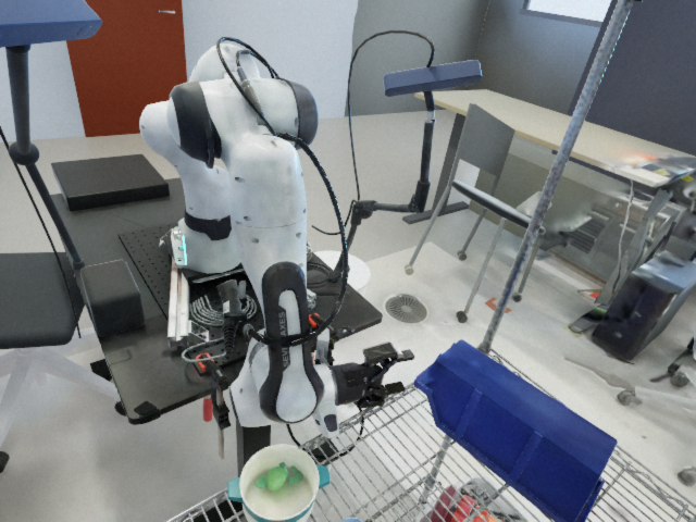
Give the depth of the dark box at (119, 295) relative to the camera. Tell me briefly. Close to 90.4 centimeters.
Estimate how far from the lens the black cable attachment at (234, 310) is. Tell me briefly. 95.4 centimeters or so.
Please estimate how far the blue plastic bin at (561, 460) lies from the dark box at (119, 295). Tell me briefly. Straight line: 88.6 centimeters.
